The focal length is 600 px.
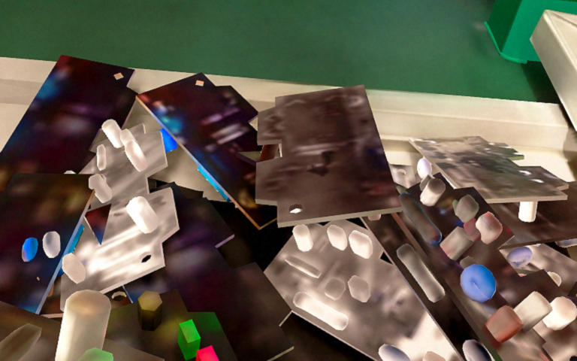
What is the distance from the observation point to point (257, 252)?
225 mm

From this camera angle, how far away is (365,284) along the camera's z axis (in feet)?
0.626

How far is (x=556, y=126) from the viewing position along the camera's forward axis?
28.3 cm

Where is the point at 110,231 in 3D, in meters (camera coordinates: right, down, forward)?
(-0.058, 0.016, 0.193)

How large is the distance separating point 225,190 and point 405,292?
73 mm

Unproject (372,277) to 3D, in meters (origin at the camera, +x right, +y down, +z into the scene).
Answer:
(0.028, 0.033, 0.201)

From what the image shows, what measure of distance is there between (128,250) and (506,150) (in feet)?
0.532

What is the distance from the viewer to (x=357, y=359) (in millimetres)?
197

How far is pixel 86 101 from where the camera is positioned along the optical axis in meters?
0.241

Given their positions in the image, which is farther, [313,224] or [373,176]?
[313,224]

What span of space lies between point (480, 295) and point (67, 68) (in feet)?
0.624

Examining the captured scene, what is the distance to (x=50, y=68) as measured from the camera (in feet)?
0.902

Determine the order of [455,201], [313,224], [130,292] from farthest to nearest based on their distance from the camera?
[313,224] > [455,201] > [130,292]

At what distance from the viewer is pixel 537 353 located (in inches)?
6.37

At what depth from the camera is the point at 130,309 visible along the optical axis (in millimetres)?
153

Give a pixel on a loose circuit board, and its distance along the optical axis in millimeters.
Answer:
(348,151), 184 millimeters

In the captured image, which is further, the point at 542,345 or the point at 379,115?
the point at 379,115

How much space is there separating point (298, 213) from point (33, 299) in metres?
0.082
